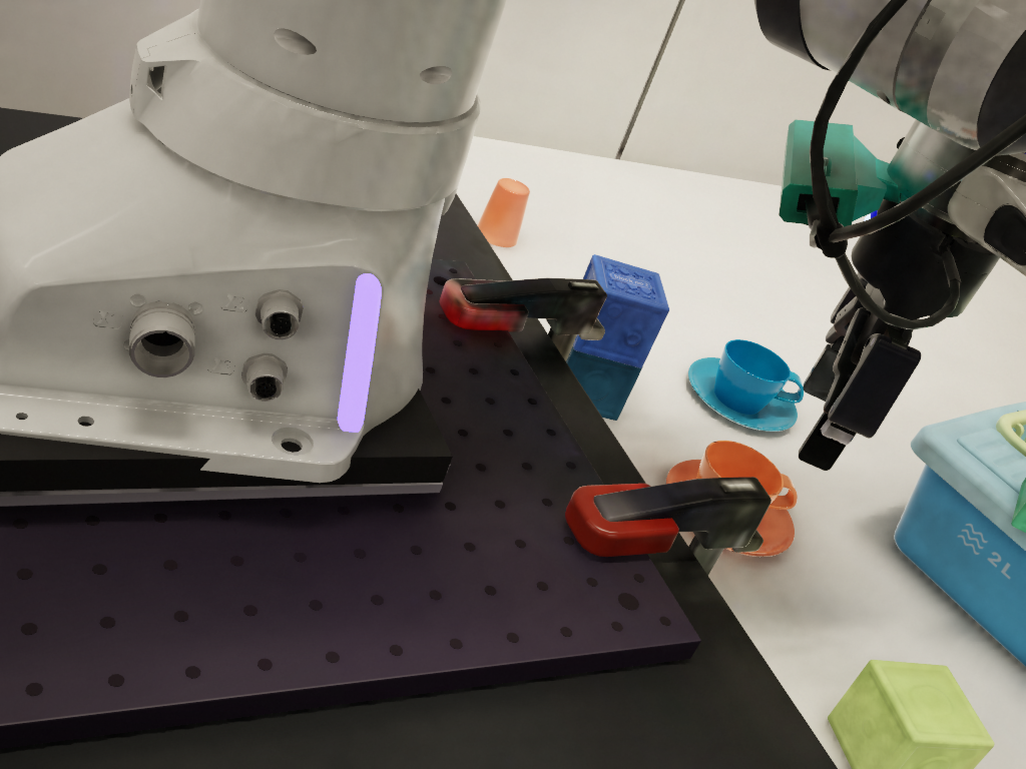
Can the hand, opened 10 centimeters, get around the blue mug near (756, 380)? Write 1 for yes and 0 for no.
1

